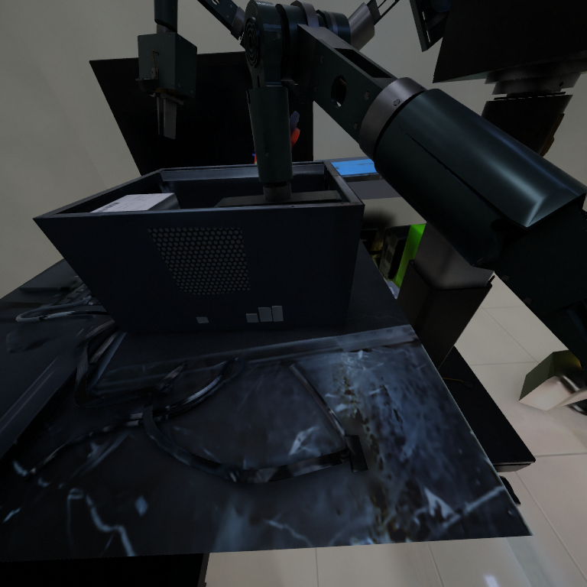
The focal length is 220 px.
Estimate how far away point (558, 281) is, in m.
0.104
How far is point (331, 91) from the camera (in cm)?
17.5
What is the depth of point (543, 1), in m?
0.242
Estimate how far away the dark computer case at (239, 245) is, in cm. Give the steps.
Physical size ≈ 36.2 cm
Opposite edges: (58, 250), (359, 243)
Size in pixels = √((359 - 58)² + (250 - 243)²) = 301 px
Distance = focal length · physical size / size in pixels = 220 · 36.2 / 301 = 26.5 cm
